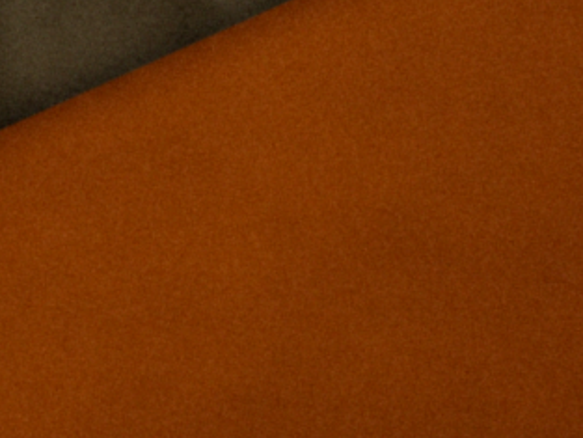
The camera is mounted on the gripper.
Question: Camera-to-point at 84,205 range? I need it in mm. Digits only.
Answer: 153

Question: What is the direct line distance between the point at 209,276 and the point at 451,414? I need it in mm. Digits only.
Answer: 38

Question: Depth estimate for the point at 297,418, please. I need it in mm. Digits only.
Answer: 130

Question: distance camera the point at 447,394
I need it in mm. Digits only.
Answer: 135

